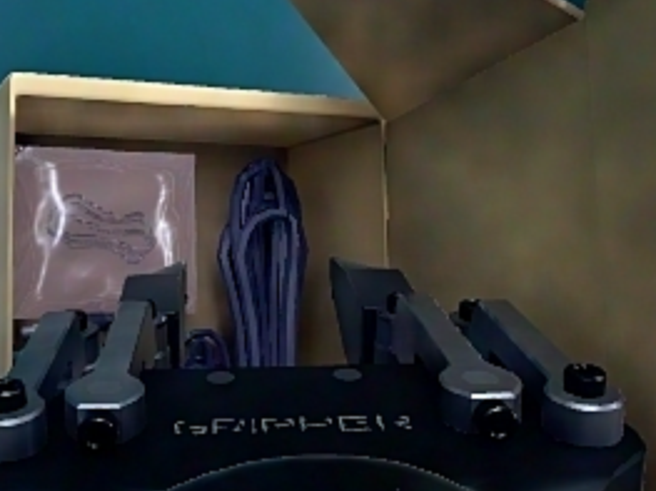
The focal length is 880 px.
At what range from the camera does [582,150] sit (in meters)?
0.144

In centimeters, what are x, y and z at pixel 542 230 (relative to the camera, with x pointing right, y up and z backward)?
(3.6, 0.3, -15.8)

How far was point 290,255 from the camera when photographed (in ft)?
0.817

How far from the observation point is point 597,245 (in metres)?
0.141

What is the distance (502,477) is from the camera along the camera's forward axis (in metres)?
0.115

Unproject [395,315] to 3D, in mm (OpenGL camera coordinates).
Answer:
(12, -12, -165)

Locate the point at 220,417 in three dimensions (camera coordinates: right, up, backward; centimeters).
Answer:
(-1.6, -2.4, -12.8)

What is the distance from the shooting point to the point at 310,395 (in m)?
0.136

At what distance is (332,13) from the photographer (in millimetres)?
204

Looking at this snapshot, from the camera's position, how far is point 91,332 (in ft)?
0.521

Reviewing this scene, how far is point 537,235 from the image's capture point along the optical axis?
0.523 ft

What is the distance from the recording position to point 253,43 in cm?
28.1
